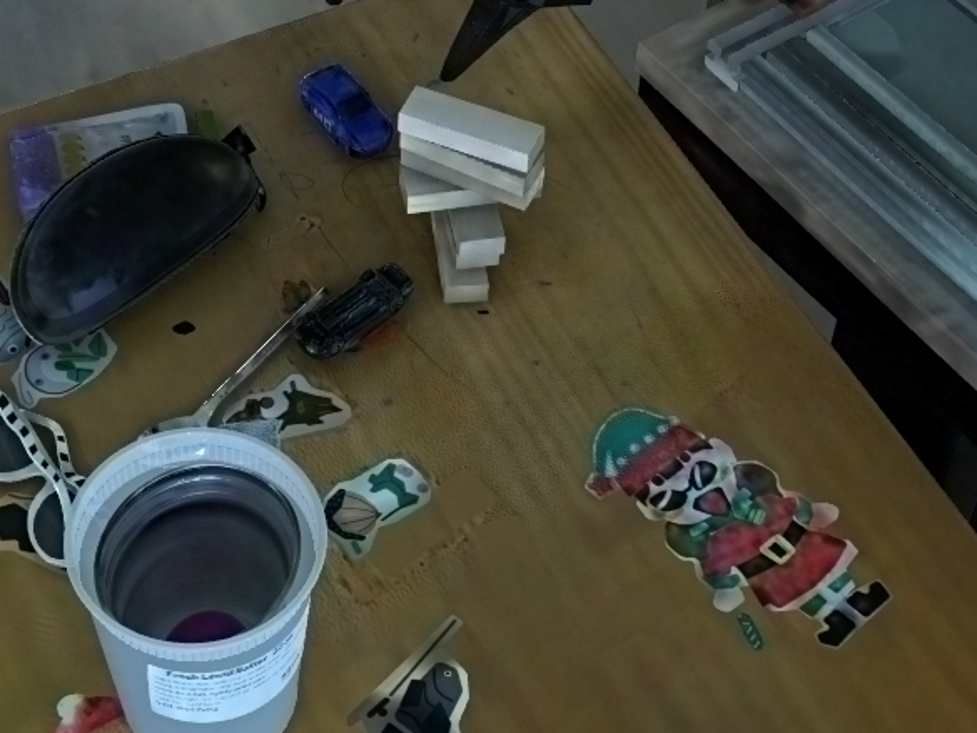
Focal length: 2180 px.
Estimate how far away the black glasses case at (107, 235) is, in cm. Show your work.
Real size ≈ 16.7 cm
Edges: (11, 304), (248, 135)
Apparent size = sqrt((248 - 11)^2 + (304 - 135)^2) = 291 px
Distance = focal length * real size / apparent size = 2180 * 16.7 / 291 = 125.1 cm
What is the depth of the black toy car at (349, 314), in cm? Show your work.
Real size ≈ 7.5 cm
Edges: (300, 350), (407, 274)
Apparent size = sqrt((407 - 300)^2 + (350 - 274)^2) = 131 px
Distance = focal length * real size / apparent size = 2180 * 7.5 / 131 = 124.8 cm
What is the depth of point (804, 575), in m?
1.090
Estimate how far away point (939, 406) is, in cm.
157.2
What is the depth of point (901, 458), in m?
1.133
